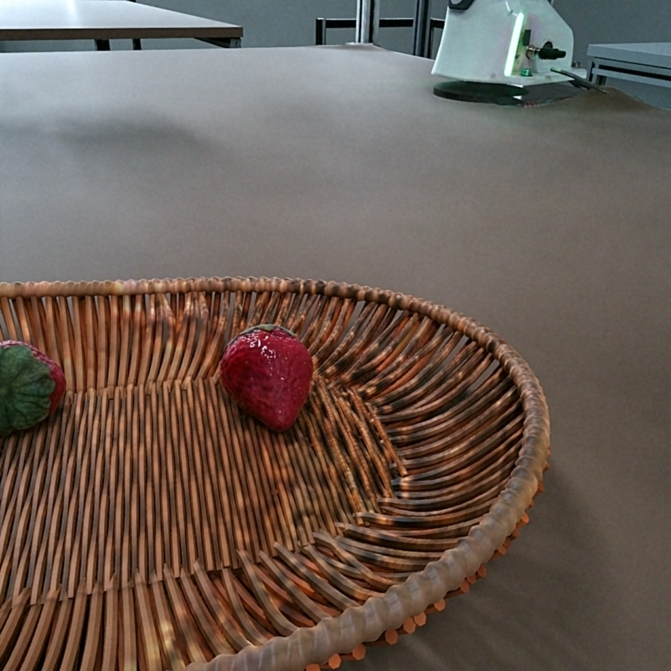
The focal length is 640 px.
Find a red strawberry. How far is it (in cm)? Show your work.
Position in the image: (265, 384)
Edges: (227, 344), (307, 397)
Size in pixels = sqrt((307 - 227)^2 + (397 - 344)^2) = 96 px
Actual size ≈ 3.4 cm
Depth = focal length * actual size / size in pixels = 640 * 3.4 / 96 = 22.7 cm
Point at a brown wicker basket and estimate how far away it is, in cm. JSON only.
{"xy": [171, 507], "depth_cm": 19.3}
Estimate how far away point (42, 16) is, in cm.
213.6
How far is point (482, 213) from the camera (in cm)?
46.7
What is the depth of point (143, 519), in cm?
18.8
